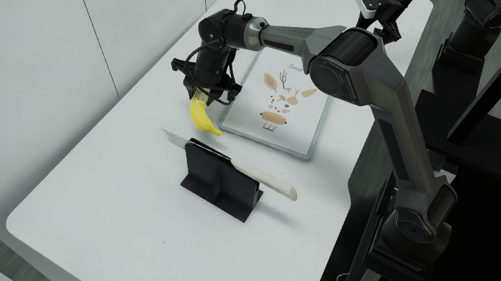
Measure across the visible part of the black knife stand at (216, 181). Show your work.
Real span ≈ 16.2 cm
Edges: (187, 164), (255, 205)
Apparent span = sqrt((255 - 187)^2 + (205 - 164)^2) = 79 px
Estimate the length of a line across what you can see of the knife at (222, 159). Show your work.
Real span ≈ 29.2 cm
Edges: (162, 131), (297, 194)
Apparent span = sqrt((297 - 162)^2 + (194 - 131)^2) = 149 px
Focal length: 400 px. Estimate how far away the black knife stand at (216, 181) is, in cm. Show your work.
Distance = focal length * real span / apparent span = 400 * 16.2 / 79 = 82.0 cm
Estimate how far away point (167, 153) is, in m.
0.89
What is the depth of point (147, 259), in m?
0.75
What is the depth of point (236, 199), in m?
0.81
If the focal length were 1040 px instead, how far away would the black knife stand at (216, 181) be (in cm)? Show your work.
Distance = focal length * real span / apparent span = 1040 * 16.2 / 79 = 213.3 cm
